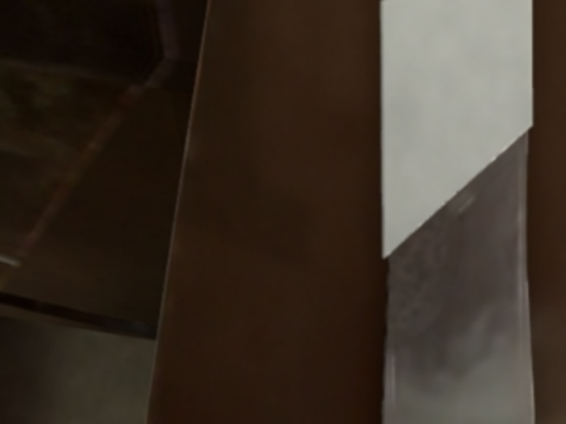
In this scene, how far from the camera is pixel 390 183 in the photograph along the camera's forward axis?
0.469 feet

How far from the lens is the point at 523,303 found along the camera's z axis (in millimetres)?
146

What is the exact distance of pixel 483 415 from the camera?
0.493ft

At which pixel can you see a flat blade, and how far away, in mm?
(447,340), 148 mm

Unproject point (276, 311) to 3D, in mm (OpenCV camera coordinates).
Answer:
(-1, 21, 154)

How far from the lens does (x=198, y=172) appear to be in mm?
150

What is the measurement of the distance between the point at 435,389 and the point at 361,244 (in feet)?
0.111

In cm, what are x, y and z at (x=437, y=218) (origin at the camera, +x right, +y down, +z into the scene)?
(3.3, 0.1, 14.4)

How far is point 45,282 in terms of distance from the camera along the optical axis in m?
0.343

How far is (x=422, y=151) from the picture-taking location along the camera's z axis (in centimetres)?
14.1

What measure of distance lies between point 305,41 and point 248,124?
0.021 meters

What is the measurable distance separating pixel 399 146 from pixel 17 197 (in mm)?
173

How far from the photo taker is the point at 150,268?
30.4 cm

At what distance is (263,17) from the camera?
0.144m

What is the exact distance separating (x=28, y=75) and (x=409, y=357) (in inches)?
4.97
